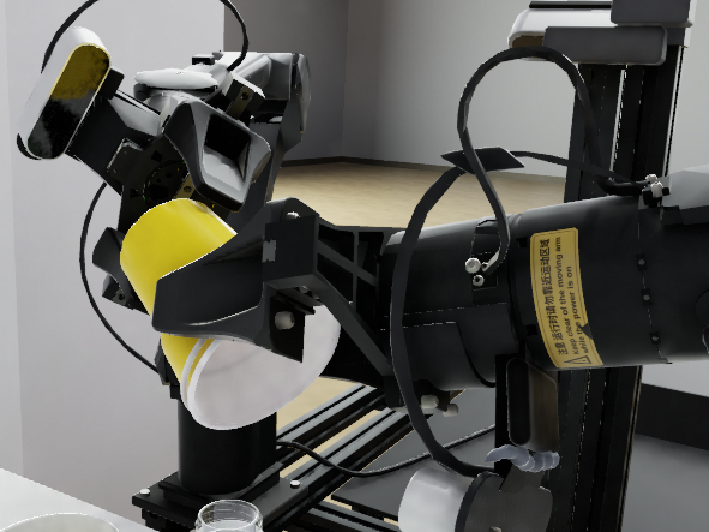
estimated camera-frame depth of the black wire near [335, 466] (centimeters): 83.0
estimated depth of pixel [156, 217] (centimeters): 34.6
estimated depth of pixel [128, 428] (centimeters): 119.0
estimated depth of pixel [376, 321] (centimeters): 27.3
